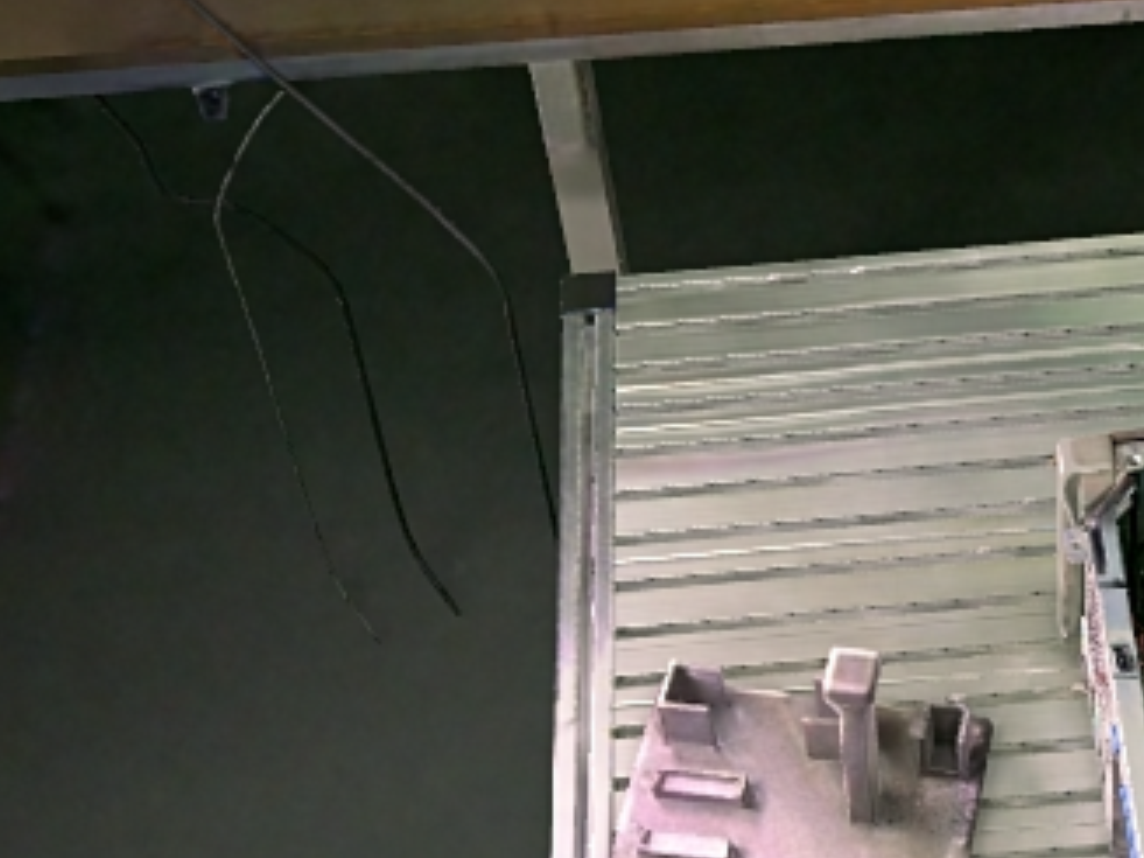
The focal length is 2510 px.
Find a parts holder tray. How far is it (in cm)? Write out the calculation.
Location: (806, 821)
Edges: (626, 791), (972, 850)
Apparent size = √((972 − 626)² + (850 − 791)²) = 351 px
Physical size ≈ 21.9 cm
Distance = focal length × physical size ÷ apparent size = 2510 × 21.9 ÷ 351 = 156.6 cm
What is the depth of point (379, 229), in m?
3.08
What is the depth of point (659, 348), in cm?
181.6
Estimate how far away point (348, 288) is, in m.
3.02
